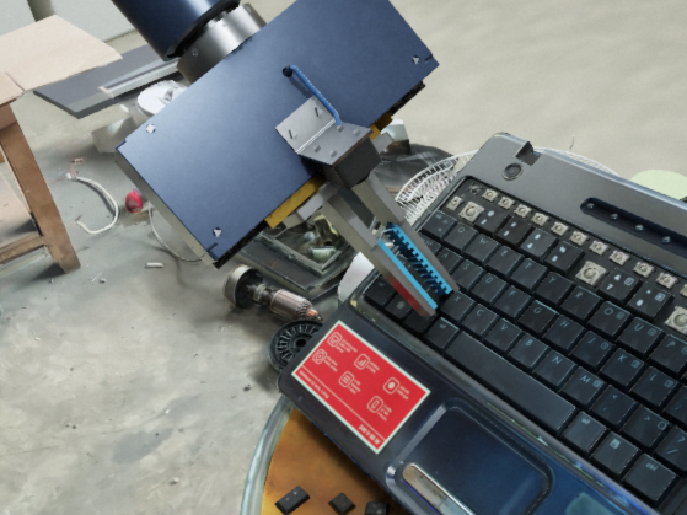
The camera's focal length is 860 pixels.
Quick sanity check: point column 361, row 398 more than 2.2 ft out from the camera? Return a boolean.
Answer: false
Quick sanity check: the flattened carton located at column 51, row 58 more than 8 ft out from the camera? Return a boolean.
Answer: false
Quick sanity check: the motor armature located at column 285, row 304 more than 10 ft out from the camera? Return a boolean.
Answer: false
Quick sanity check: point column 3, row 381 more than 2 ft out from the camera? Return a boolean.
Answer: true
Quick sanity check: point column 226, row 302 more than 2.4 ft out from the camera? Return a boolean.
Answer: true
